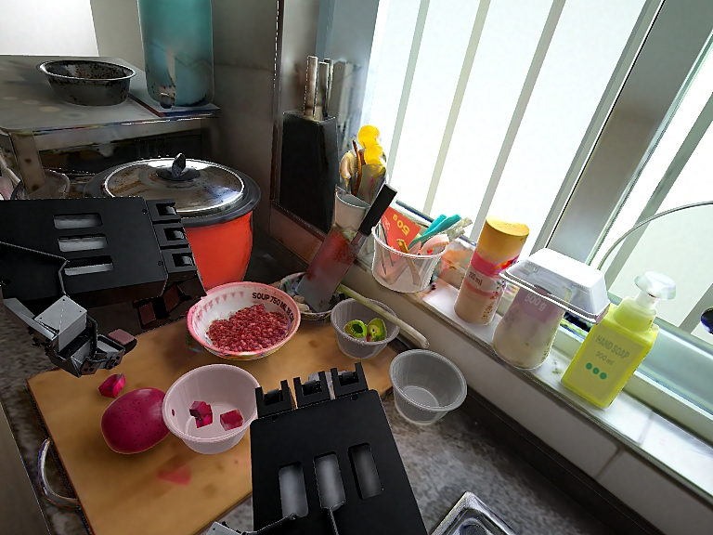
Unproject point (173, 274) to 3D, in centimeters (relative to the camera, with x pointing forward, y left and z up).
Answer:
(43.8, 19.1, -0.7)

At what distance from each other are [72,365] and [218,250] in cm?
35.0

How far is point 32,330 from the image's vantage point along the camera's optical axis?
0.35 metres

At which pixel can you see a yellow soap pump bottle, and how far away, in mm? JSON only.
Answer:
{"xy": [603, 360], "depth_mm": 555}

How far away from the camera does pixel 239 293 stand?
77.5 centimetres

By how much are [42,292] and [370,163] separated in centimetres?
57.3

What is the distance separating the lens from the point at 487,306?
26.27 inches

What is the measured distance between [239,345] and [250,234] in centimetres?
22.5

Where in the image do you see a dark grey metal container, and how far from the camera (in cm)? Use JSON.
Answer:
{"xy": [82, 91], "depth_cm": 80.9}

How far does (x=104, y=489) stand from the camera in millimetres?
502

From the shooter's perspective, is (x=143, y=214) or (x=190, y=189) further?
(x=190, y=189)

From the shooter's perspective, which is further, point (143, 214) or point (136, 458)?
point (136, 458)

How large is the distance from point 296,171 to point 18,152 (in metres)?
0.47

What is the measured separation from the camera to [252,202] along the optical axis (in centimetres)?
74.9

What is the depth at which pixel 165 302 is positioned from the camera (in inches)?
20.47

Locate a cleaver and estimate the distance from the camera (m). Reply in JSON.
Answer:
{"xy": [343, 244], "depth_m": 0.783}

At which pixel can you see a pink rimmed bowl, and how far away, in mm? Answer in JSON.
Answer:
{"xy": [211, 308], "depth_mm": 743}

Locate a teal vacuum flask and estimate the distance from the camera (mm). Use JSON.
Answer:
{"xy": [187, 45], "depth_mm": 825}

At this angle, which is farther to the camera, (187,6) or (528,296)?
(187,6)

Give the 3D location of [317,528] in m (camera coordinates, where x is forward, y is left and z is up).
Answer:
(0.269, 0.025, -0.166)

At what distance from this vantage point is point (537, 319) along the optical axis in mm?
579

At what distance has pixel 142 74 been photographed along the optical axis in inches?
43.60
